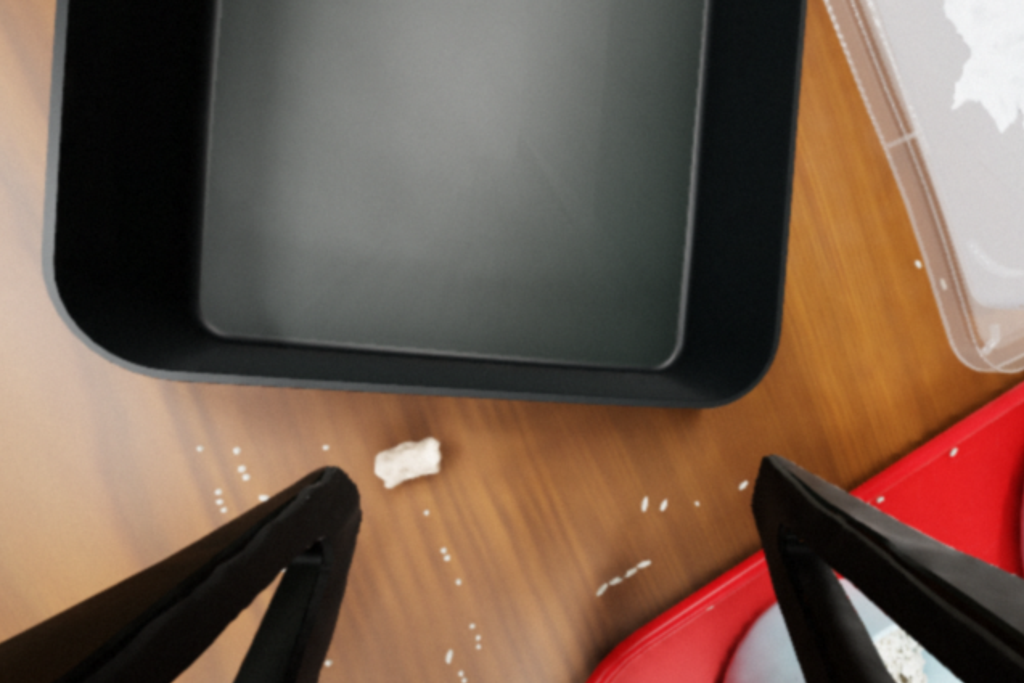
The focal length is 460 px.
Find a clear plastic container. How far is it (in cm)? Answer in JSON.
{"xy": [859, 32], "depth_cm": 18.8}
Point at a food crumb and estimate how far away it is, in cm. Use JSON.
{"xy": [409, 453], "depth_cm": 15.0}
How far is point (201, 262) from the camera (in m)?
0.141
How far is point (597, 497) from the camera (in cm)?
17.7
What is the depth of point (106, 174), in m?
0.109
